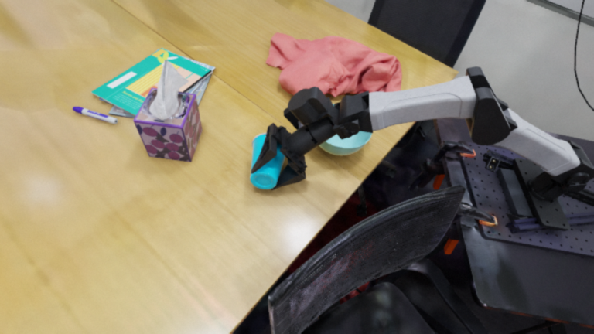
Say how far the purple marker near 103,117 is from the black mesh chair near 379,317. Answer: approx. 945 mm
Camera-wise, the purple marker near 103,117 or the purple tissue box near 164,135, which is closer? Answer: the purple tissue box
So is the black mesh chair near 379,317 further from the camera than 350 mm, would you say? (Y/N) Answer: Y
